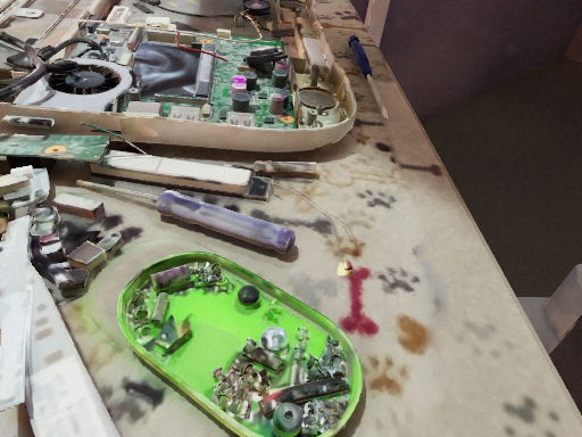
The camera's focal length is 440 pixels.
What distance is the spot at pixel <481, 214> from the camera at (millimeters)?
1401
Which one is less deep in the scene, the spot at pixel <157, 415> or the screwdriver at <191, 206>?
spot at pixel <157, 415>
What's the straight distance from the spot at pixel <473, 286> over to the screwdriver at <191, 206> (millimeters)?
110
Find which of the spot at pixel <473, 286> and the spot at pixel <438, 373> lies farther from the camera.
spot at pixel <473, 286>
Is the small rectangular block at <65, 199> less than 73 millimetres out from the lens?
No
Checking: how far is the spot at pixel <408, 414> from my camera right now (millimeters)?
124
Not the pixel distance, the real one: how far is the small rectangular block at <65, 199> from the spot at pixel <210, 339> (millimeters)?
83
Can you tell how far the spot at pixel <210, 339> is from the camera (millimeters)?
133
